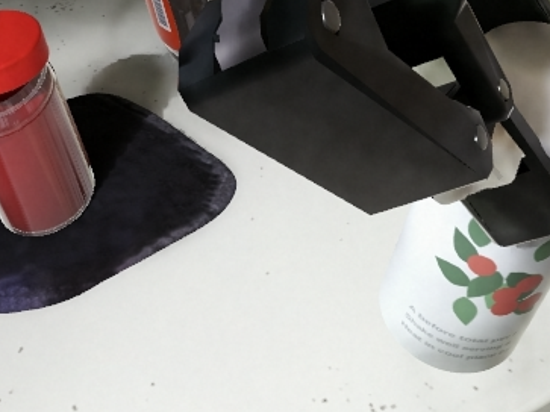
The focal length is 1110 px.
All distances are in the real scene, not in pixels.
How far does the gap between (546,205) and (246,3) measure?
0.095 meters

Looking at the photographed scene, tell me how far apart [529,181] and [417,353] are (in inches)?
3.25

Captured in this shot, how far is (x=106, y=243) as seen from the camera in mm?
702

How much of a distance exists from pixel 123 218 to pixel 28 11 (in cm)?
26.9

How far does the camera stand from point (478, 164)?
0.197 meters

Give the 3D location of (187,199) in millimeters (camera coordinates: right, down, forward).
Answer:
(-56, -5, 710)

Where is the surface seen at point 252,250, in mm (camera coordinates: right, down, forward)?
(-14, 27, 681)

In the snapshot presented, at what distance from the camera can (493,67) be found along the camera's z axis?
0.702 feet

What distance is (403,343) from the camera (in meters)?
0.302

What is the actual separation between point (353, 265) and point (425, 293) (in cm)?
37.3

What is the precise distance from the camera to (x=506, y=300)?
0.275m

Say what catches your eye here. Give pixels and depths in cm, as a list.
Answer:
- bottle (41, 137): 65.6 cm
- black pot holder (184, 181): 72.3 cm

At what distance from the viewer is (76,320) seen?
2.198ft

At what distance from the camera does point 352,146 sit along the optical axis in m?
0.187

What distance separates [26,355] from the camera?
659 mm
